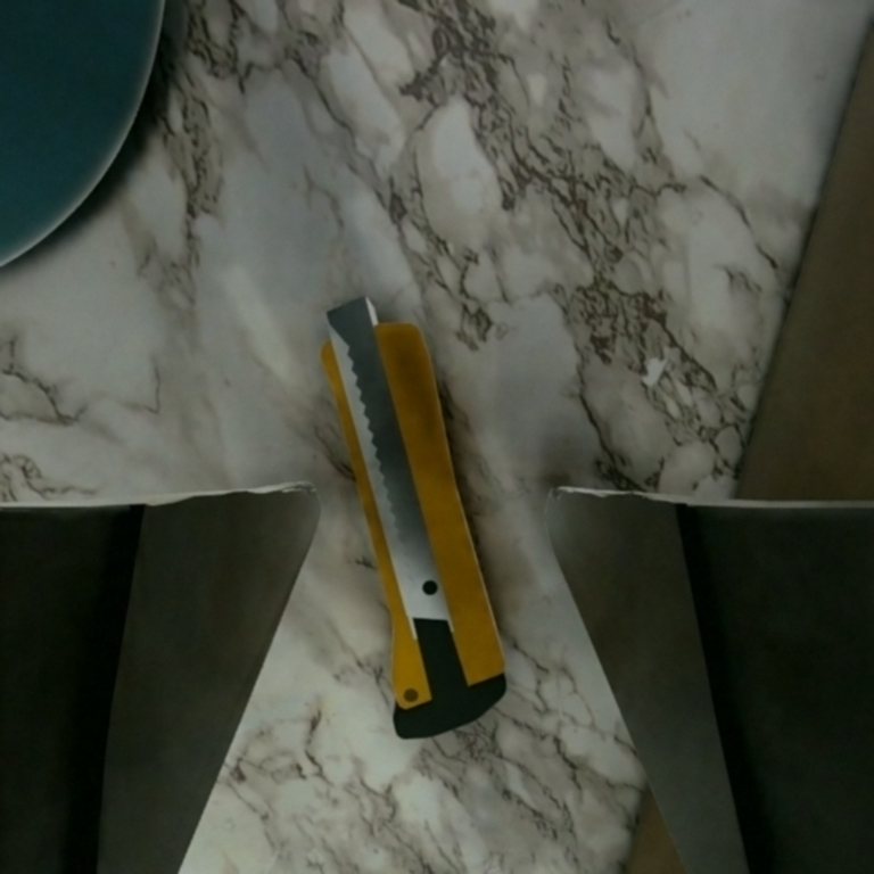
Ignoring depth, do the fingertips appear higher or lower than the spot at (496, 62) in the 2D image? Lower.
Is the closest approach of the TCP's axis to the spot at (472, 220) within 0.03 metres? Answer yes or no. No.
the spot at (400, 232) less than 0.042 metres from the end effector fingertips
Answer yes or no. No.
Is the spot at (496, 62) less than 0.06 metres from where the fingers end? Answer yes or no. No.
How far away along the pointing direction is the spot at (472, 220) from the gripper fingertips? 0.054 metres.
